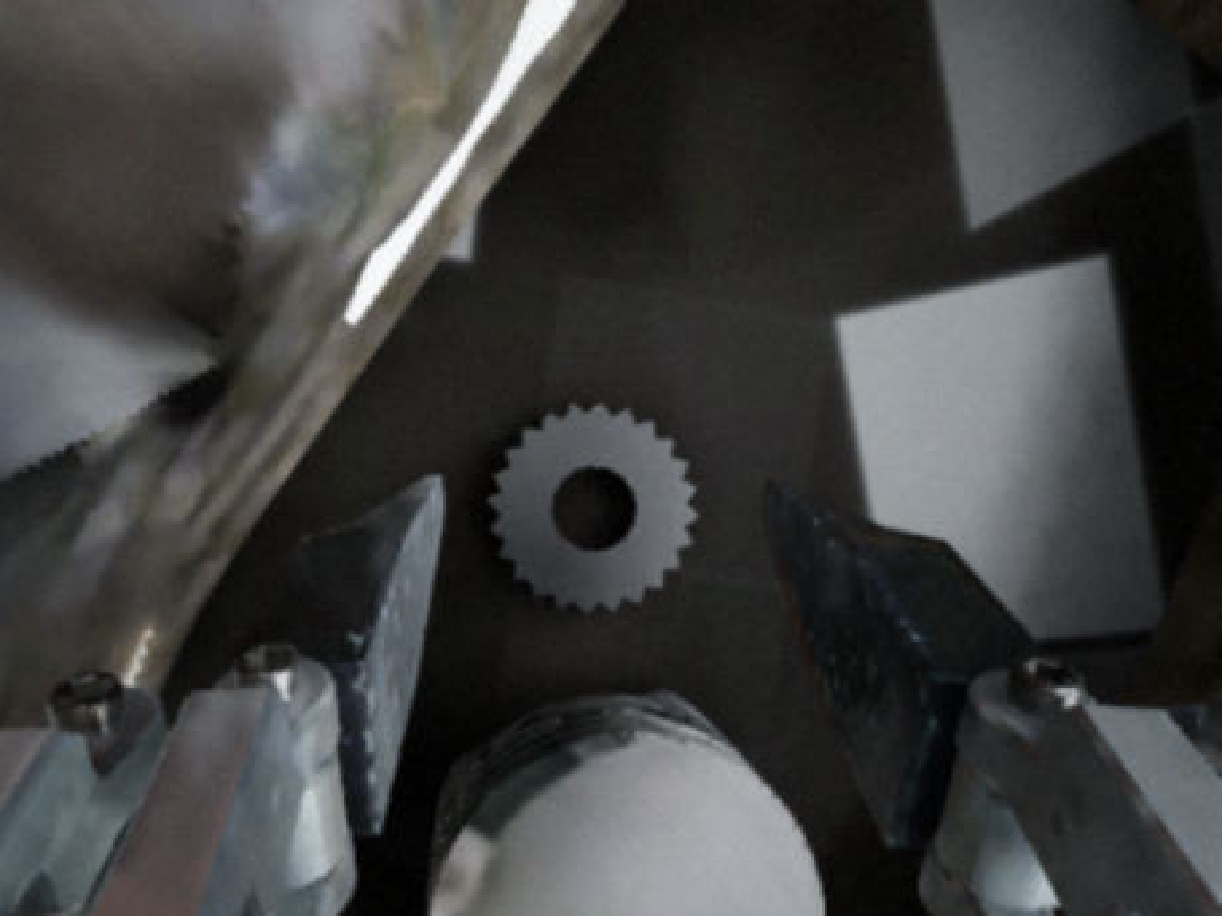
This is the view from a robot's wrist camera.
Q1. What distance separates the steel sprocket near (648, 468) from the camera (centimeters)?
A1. 16.5

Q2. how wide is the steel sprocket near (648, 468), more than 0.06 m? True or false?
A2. false

